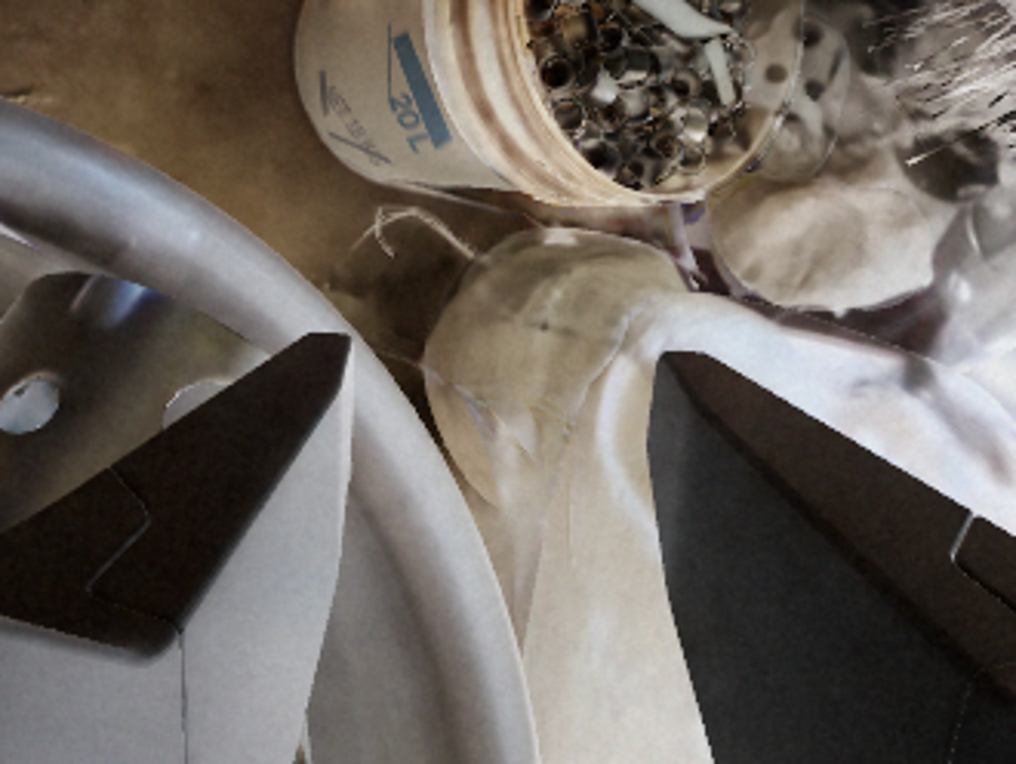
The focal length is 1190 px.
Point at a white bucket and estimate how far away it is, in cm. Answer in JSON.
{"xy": [435, 56], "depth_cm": 88.2}
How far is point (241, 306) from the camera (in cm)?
30.5
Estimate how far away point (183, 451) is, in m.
0.076
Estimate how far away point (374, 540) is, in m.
0.340
